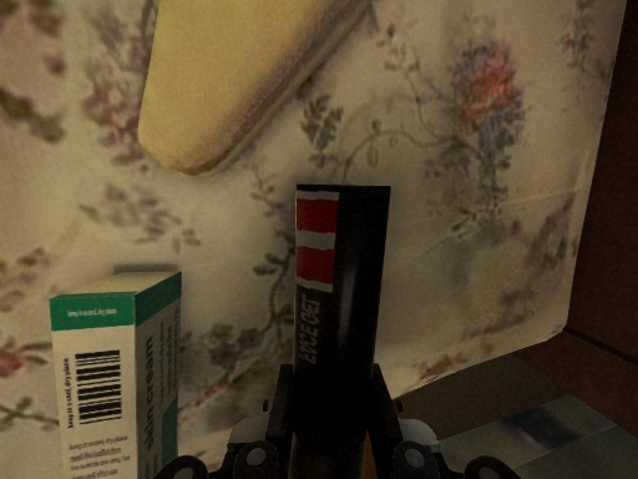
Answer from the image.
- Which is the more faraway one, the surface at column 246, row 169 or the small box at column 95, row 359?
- the surface at column 246, row 169
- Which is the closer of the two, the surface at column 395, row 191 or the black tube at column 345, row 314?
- the black tube at column 345, row 314
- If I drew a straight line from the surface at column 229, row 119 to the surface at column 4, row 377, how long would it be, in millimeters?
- 149 millimetres
